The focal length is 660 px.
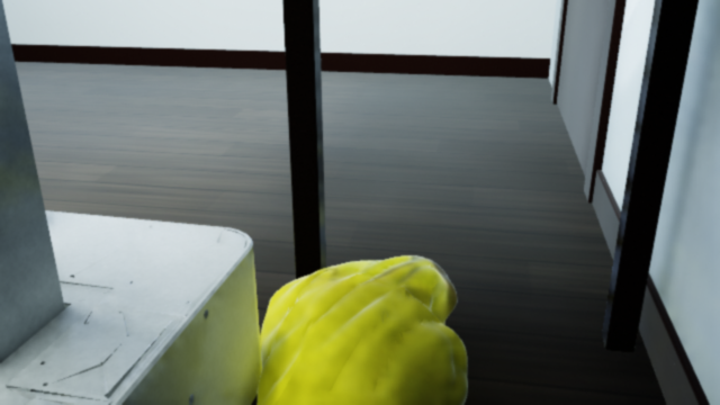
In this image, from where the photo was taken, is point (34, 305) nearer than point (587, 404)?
Yes

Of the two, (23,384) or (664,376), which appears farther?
(664,376)

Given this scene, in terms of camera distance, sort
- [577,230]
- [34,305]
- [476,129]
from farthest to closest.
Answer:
1. [476,129]
2. [577,230]
3. [34,305]

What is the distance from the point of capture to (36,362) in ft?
1.770

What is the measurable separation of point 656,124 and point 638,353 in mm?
340

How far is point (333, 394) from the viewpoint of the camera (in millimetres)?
713

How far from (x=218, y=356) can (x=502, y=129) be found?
4.920ft

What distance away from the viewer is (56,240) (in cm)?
75.2

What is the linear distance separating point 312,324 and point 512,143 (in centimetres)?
123.0

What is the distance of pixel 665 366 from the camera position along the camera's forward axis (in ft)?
2.833

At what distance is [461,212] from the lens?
142.8cm

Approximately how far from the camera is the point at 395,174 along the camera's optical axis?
1.643m

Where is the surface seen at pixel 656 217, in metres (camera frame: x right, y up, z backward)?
(0.390, -0.020, -0.871)

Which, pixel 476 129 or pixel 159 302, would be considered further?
pixel 476 129

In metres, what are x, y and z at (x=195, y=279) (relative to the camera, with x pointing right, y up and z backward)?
(-0.166, -0.078, -0.667)

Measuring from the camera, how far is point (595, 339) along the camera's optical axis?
98.6 centimetres

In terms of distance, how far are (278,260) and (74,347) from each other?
672 mm

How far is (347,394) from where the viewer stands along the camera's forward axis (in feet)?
2.318

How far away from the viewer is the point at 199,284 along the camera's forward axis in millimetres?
659

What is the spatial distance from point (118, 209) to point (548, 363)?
0.969 m

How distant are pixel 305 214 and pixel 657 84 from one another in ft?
1.622

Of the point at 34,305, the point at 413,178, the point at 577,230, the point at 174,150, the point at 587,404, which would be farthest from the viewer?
the point at 174,150

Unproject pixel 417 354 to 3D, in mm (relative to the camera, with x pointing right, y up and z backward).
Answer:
(65, -172, -749)
